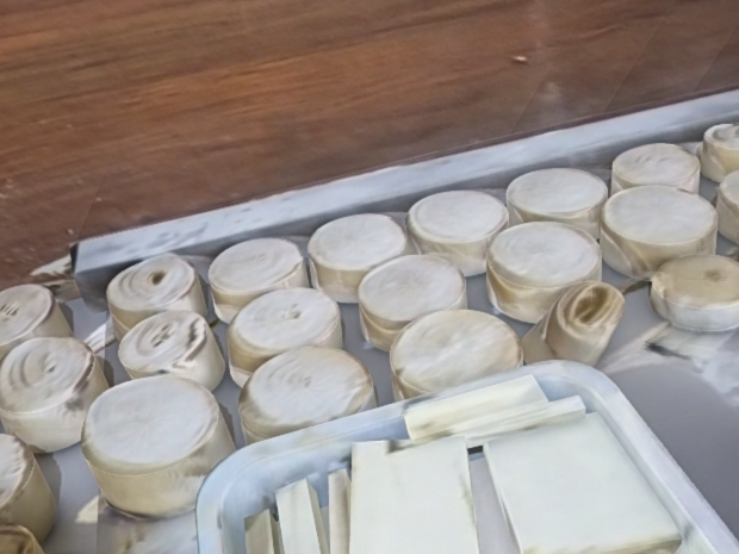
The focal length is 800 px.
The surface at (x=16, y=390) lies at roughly 553 mm from the camera.
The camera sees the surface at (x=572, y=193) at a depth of 676 mm.
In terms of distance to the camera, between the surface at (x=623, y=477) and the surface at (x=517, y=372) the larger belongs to the surface at (x=517, y=372).
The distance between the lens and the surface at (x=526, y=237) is 628 mm.
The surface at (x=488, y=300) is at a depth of 625 mm.
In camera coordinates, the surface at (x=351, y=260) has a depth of 639 mm.
